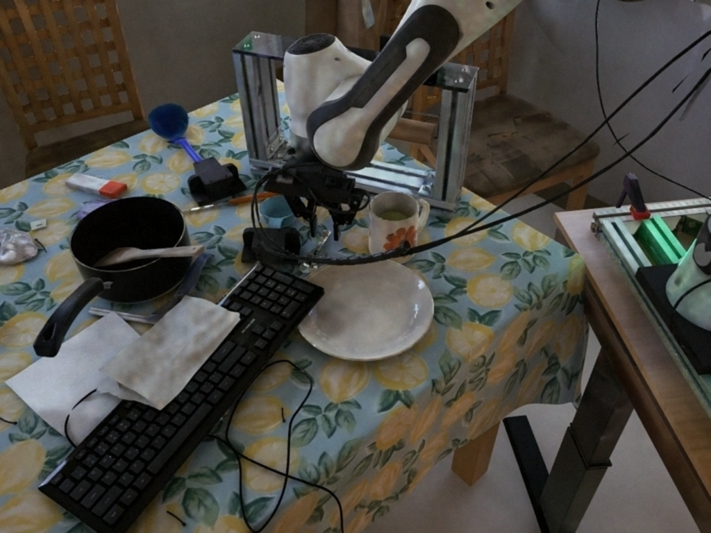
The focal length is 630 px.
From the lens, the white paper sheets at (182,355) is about 89.3 cm away.
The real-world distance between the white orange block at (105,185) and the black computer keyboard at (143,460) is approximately 64.2 cm.
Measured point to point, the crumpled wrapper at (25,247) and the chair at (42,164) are 86.4 cm apart.
